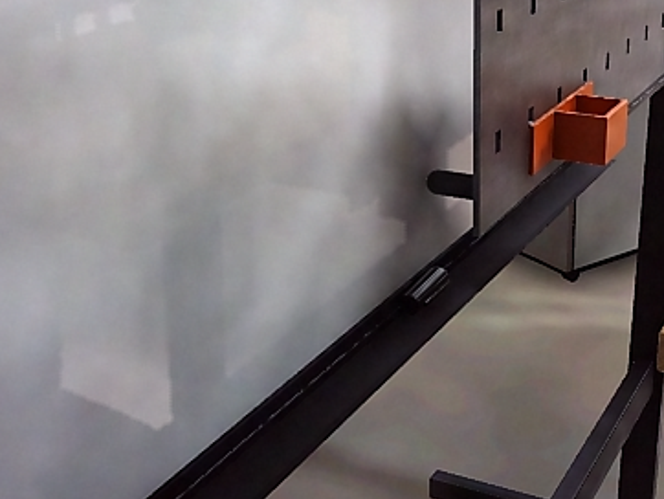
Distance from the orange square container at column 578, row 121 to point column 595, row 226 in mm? 1558
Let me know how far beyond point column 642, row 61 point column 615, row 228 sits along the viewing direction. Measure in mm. 1361
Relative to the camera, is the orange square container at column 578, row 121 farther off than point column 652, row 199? no
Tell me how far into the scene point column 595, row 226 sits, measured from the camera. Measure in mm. 2174
